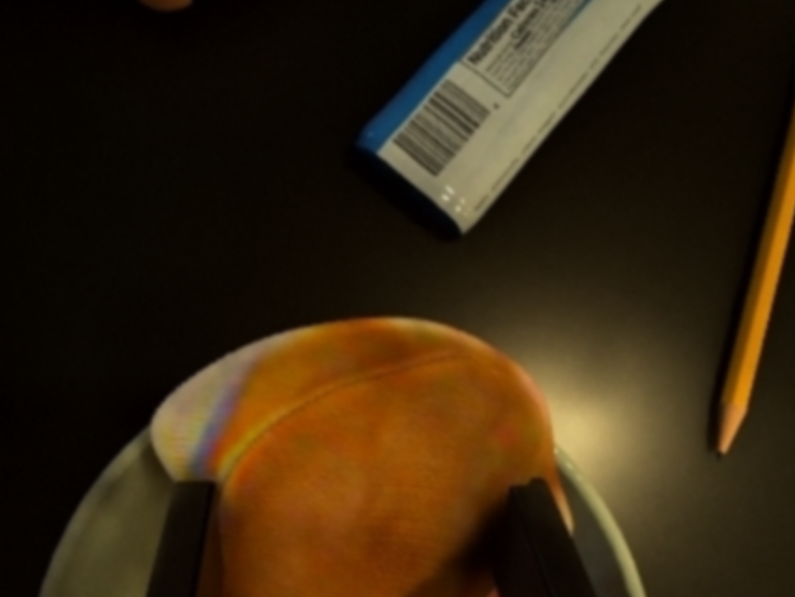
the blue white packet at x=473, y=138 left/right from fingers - right: 37 millimetres
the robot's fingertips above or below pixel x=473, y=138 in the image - below
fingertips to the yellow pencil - 172 millimetres
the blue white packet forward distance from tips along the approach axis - 106 millimetres
